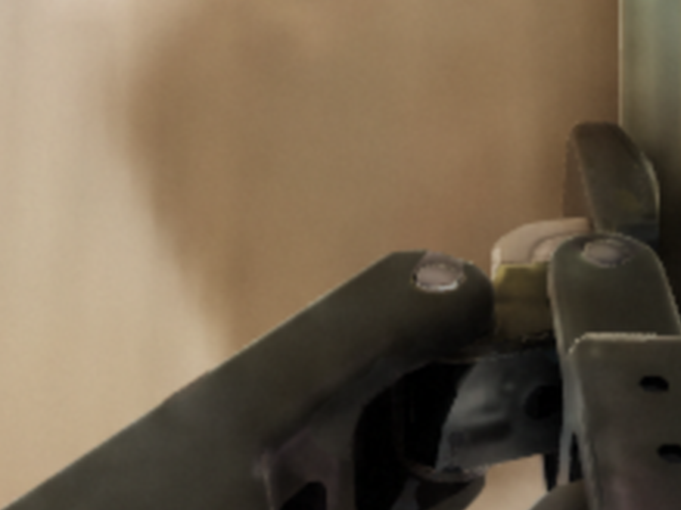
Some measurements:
Prompt: What's the z-distance of the spot at pixel (x=567, y=393) from the camera, in centimeters? Return JSON.
Response: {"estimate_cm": 10.6}

Prompt: Could you tell me how far apart the spot at pixel (x=623, y=200) and the spot at pixel (x=303, y=116) really are, in centimeters? Return JSON.
Response: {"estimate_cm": 9.3}

Prompt: Hey, which is nearer the camera, the spot at pixel (x=623, y=200) or the spot at pixel (x=303, y=116)? Return JSON.
Response: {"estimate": "spot at pixel (x=623, y=200)"}

Prompt: What's the front-to-back distance from the spot at pixel (x=576, y=41) to the spot at pixel (x=35, y=82), relative to the camera, in centimeters? Return JSON.
Response: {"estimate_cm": 6.4}

Prompt: Distance of the spot at pixel (x=73, y=296) from the lens, in centimeters? Return JSON.
Response: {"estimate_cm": 24.4}

Prompt: Estimate how far from the lens the spot at pixel (x=377, y=228) is. I need it in centimeters. Return JSON.
Response: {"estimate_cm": 20.8}

